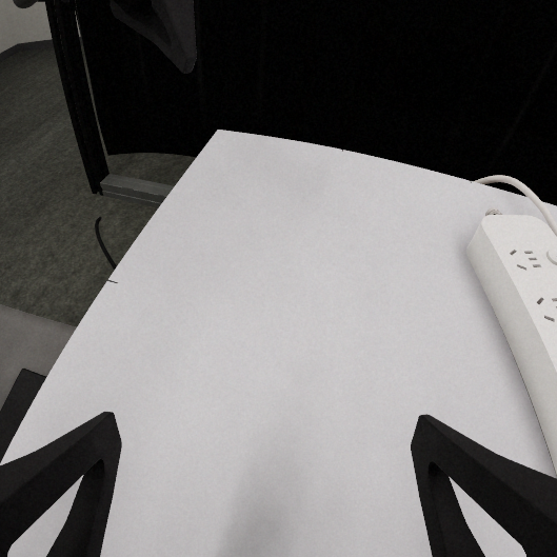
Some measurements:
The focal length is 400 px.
How far away from the viewer does pixel (x=45, y=263) sit (cm)?
Answer: It's about 112.3 cm away.
what depth is pixel (x=492, y=218) at
Give it in cm.
Answer: Maybe 26.4 cm.
what is distance between pixel (x=200, y=504) and pixel (x=166, y=316)
Give it in cm.
Answer: That's roughly 11.3 cm.
